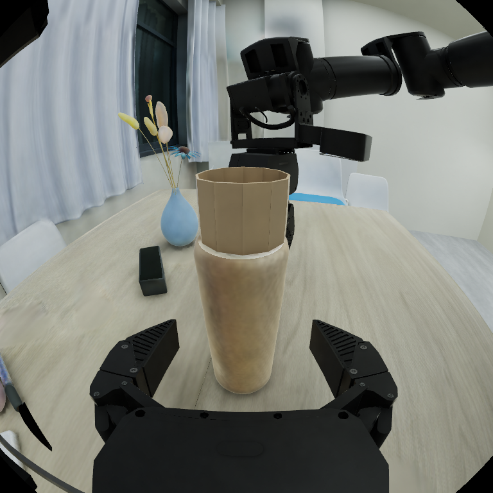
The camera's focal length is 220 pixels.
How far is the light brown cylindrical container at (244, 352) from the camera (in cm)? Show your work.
Physical size ≈ 5.7 cm
Edges: (197, 280), (284, 280)
Apparent size = 284 − 197 = 87 px
Distance = focal length × physical size ÷ apparent size = 220 × 5.7 ÷ 87 = 14.4 cm
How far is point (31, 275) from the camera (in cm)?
35.4
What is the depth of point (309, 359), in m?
0.238
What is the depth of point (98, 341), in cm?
24.4
